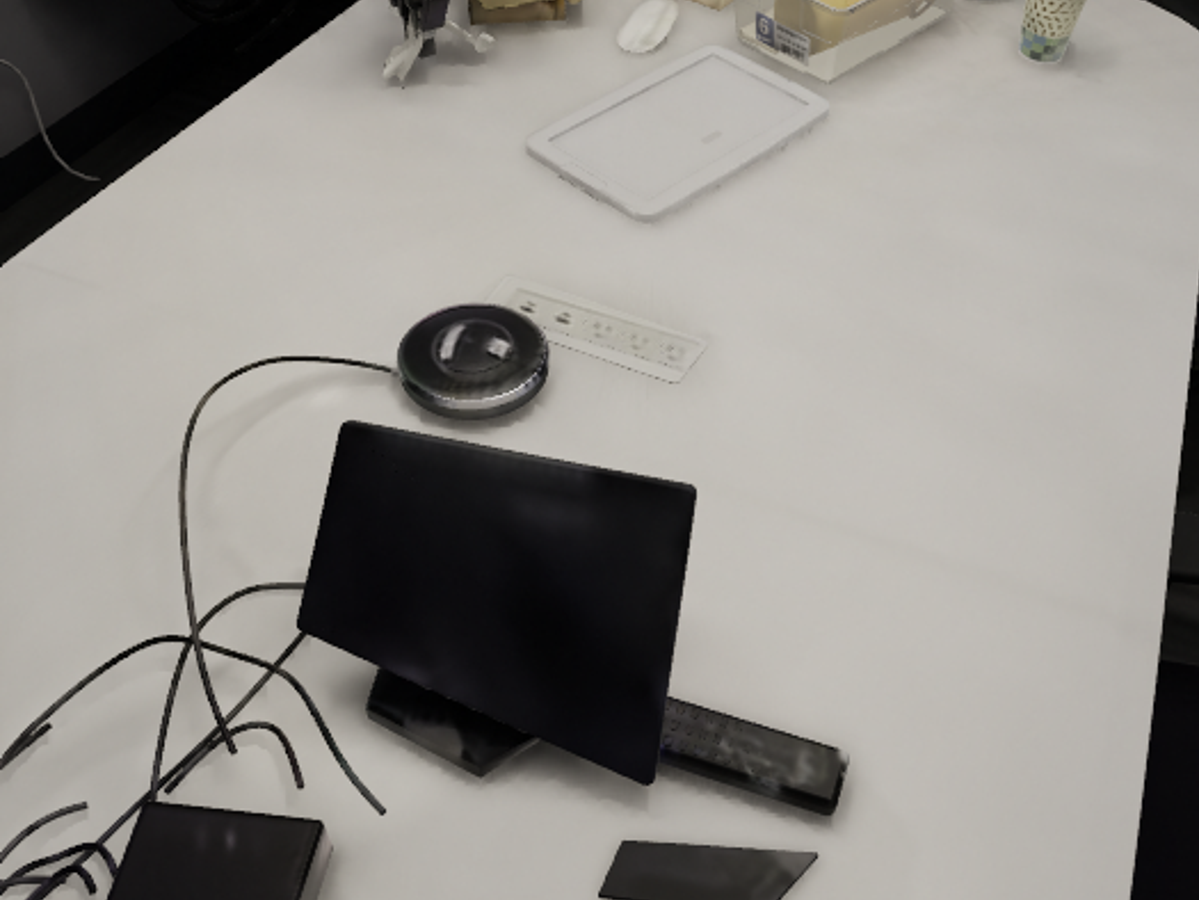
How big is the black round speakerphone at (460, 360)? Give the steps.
True size ≈ 13.8 cm
Edge pixels: (397, 360), (550, 360)
Apparent size = 550 - 397 = 153 px
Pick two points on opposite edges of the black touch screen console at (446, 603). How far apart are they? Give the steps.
True size ≈ 26.5 cm
Edge pixels: (306, 577), (673, 647)
Apparent size = sqrt((673 - 306)^2 + (647 - 577)^2) = 374 px
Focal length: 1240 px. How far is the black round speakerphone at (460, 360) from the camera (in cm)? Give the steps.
Depth = focal length * true size / apparent size = 1240 * 13.8 / 153 = 111.8 cm
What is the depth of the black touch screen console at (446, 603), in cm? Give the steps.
Depth = focal length * true size / apparent size = 1240 * 26.5 / 374 = 87.9 cm
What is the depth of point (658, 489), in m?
0.83
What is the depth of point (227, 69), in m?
2.79
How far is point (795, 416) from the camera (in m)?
1.15
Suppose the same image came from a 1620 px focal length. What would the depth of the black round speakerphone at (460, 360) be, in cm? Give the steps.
Depth = focal length * true size / apparent size = 1620 * 13.8 / 153 = 146.1 cm
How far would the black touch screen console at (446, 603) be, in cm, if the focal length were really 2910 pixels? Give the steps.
Depth = focal length * true size / apparent size = 2910 * 26.5 / 374 = 206.2 cm
